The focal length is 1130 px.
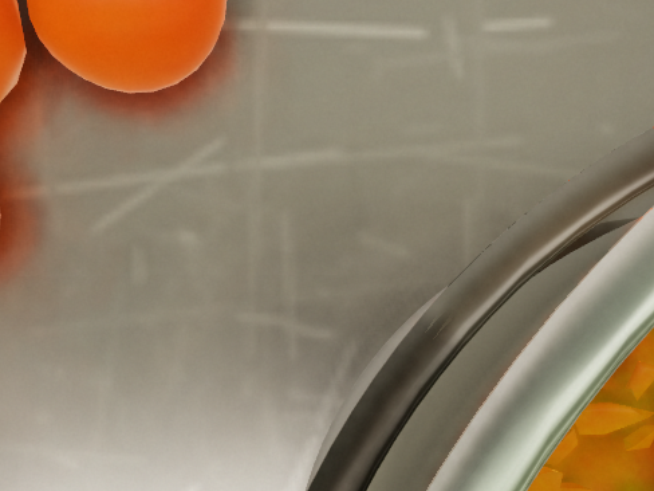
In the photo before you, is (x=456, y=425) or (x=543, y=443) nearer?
(x=543, y=443)

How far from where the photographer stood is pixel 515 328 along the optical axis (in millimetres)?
112

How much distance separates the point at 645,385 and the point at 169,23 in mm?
86

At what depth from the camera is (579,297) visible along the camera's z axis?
0.217ft

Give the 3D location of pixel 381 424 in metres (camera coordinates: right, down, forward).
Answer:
(0.005, 0.017, 0.105)

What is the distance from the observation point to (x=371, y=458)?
0.344 ft

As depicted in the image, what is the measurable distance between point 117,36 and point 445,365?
0.279 ft

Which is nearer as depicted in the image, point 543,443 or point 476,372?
point 543,443

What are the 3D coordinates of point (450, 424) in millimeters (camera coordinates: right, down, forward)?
(11, 16, 103)

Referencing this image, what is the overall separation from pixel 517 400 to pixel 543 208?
45 millimetres

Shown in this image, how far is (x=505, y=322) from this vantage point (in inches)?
4.85

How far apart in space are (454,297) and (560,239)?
11 millimetres

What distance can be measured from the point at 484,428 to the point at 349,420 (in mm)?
41

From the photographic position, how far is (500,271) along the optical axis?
0.11 m

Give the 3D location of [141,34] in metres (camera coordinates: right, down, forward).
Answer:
(-0.028, -0.031, 0.167)

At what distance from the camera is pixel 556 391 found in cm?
6.6

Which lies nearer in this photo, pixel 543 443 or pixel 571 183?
pixel 543 443

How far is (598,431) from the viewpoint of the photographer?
0.13m

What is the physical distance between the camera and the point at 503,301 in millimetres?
107

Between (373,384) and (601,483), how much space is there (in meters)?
0.04

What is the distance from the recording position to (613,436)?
0.13 m
